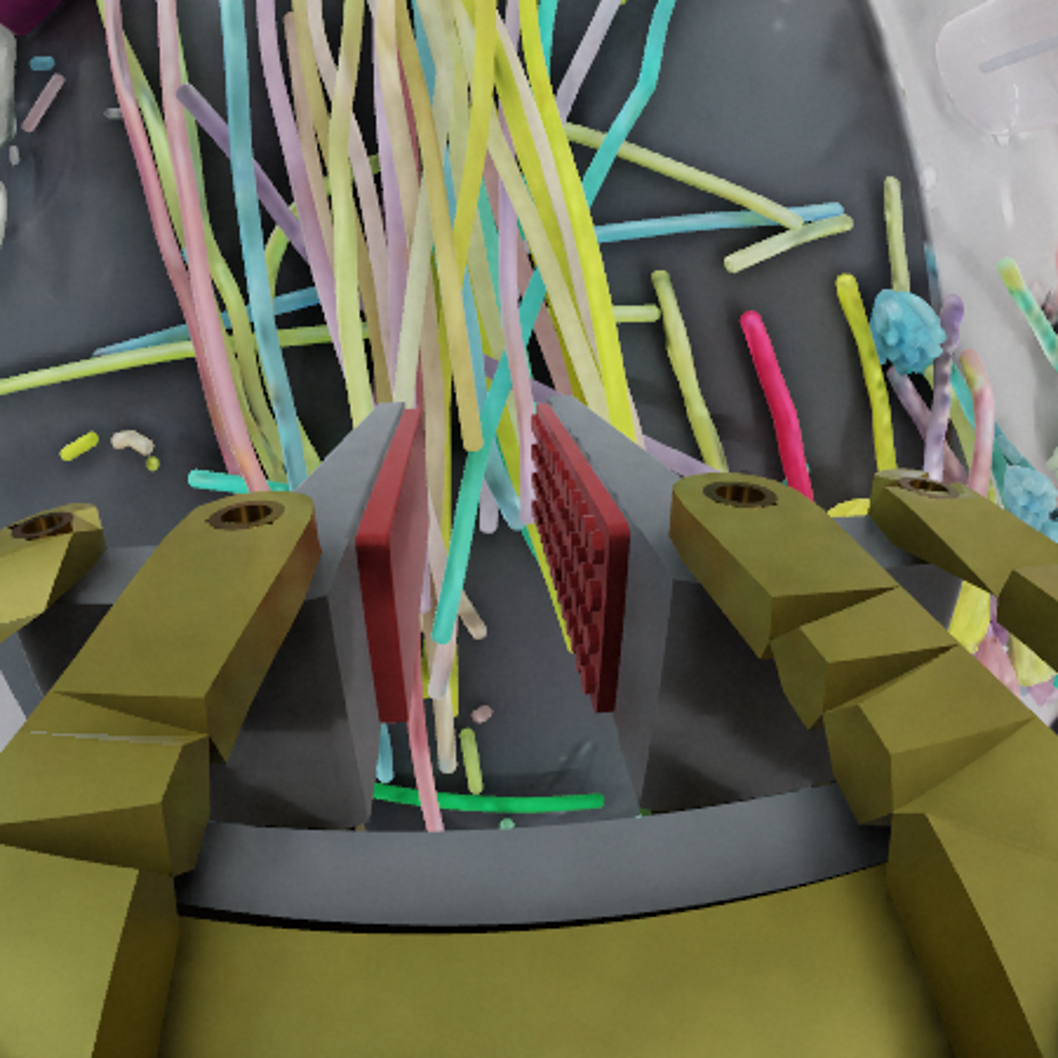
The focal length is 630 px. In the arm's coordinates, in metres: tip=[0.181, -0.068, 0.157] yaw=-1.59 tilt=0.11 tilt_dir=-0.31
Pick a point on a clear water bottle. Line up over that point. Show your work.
Clear water bottle: pixel (986, 59)
Where the gripper would land: (463, 418)
Gap right in the picture ≈ 0.221 m
Gap up in the picture ≈ 0.155 m
Picture right, in the arm's axes = (cos(yaw), sin(yaw)) = (cos(-1.59), sin(-1.59)) = (-0.019, -1.000)
Picture up, in the arm's axes = (-sin(yaw), cos(yaw)) = (1.000, -0.019)
Move = gap right * picture right + gap up * picture up = 0.221 * (-0.019, -1.000) + 0.155 * (1.000, -0.019) = (0.151, -0.224) m
New position = tip + move = (0.181, -0.068) + (0.151, -0.224) = (0.332, -0.292) m
Distance to move = sqrt(0.151^2 + (-0.224)^2) = 0.270 m
Lined up before the move (within 0.02 m)? 0.270 >= 0.02, so no
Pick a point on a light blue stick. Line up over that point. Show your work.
Light blue stick: pixel (269, 344)
Where the gripper would land: (463, 418)
Gap right in the picture ≈ -0.062 m
Gap up in the picture ≈ 0.026 m
Picture right, in the arm's axes = (cos(yaw), sin(yaw)) = (cos(-1.59), sin(-1.59)) = (-0.019, -1.000)
Picture up, in the arm's axes = (-sin(yaw), cos(yaw)) = (1.000, -0.019)
Move = gap right * picture right + gap up * picture up = -0.062 * (-0.019, -1.000) + 0.026 * (1.000, -0.019) = (0.027, 0.062) m
New position = tip + move = (0.181, -0.068) + (0.027, 0.062) = (0.208, -0.006) m
Distance to move = sqrt(0.027^2 + 0.062^2) = 0.068 m
Lined up before the move (within 0.02 m)? 0.068 >= 0.02, so no
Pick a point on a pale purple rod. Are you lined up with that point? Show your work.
Pale purple rod: pixel (273, 90)
Where the gripper would land: (463, 418)
Gap right in the picture ≈ -0.060 m
Gap up in the picture ≈ 0.119 m
Picture right, in the arm's axes = (cos(yaw), sin(yaw)) = (cos(-1.59), sin(-1.59)) = (-0.019, -1.000)
Picture up, in the arm's axes = (-sin(yaw), cos(yaw)) = (1.000, -0.019)
Move = gap right * picture right + gap up * picture up = -0.060 * (-0.019, -1.000) + 0.119 * (1.000, -0.019) = (0.120, 0.058) m
New position = tip + move = (0.181, -0.068) + (0.120, 0.058) = (0.301, -0.010) m
Distance to move = sqrt(0.120^2 + 0.058^2) = 0.133 m
Lined up (within 0.02 m)? 0.133 >= 0.02, so no
